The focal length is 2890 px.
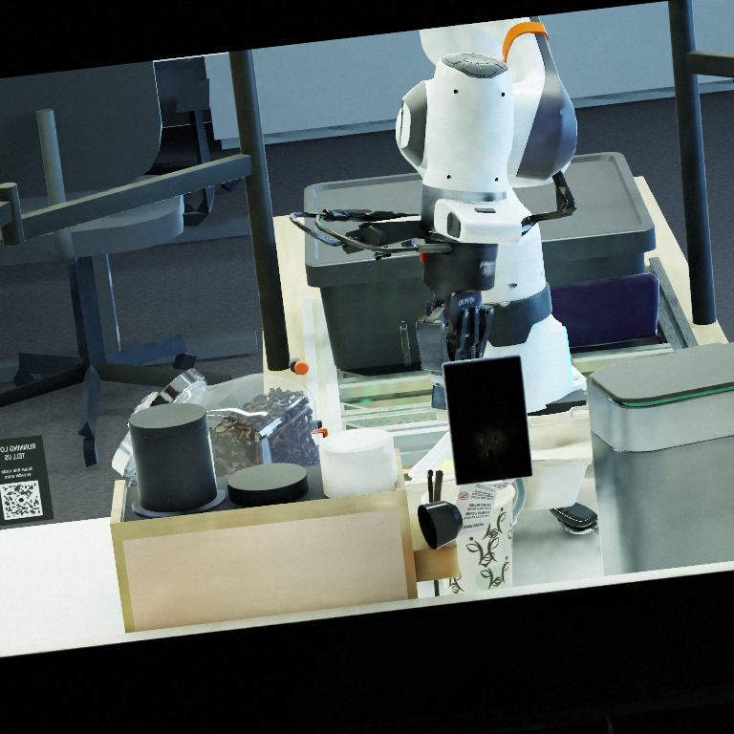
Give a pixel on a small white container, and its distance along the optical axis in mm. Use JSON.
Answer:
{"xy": [346, 455], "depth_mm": 2492}

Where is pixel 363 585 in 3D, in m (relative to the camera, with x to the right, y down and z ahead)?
(-0.003, 0.191, 2.524)

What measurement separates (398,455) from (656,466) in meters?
0.24

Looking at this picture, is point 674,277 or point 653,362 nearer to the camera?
point 653,362

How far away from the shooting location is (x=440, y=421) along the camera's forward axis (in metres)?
3.54

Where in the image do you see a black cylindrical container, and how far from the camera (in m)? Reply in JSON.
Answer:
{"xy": [167, 465], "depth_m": 2.501}

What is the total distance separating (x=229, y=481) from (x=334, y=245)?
42.0 centimetres

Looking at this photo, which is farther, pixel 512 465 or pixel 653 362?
pixel 653 362

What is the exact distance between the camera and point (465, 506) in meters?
2.56

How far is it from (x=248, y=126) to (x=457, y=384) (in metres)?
1.42

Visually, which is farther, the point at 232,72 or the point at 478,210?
the point at 232,72

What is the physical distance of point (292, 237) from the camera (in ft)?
14.82

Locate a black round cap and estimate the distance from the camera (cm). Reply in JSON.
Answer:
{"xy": [290, 486], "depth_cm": 251.5}

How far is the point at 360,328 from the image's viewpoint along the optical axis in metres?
3.75

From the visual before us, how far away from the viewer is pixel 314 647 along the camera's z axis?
250.5 cm

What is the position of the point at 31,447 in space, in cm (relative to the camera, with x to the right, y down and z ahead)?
(-28.4, 6.8, 244.6)

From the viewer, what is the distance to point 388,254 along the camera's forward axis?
9.717 ft

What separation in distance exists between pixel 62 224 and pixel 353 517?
1249 mm

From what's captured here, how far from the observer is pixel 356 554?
99.01 inches

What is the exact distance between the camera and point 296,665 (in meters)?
2.51
